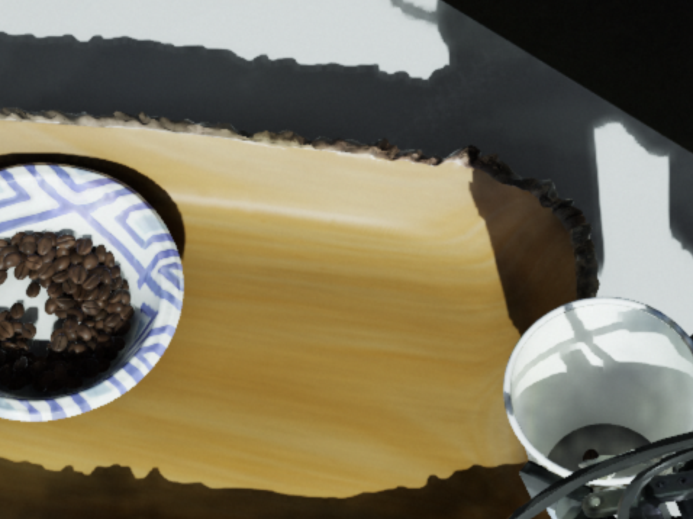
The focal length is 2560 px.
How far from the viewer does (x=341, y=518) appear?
1.31 metres

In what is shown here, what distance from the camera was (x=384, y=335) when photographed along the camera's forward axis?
1.36m

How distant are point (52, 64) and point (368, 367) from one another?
0.27 m

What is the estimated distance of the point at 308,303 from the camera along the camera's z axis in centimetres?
137.3

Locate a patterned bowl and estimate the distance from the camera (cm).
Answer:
[54, 205], 137.3 cm

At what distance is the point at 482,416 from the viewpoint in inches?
52.82

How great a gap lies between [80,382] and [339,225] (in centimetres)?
16.6

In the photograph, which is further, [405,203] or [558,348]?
[405,203]

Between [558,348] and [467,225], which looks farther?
[467,225]

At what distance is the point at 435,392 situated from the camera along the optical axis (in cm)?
134.9

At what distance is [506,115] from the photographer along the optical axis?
145.5cm

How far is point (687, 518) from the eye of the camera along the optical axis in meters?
1.07

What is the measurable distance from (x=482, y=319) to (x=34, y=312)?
0.24 metres

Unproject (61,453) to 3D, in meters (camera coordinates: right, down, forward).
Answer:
(-0.147, 0.100, 1.324)

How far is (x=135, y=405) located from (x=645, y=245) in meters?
0.30

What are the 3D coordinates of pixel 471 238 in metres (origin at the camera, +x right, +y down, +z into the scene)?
(0.067, -0.011, 1.379)

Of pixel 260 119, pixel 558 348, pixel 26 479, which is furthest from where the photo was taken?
pixel 260 119

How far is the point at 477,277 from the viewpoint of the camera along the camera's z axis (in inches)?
54.26
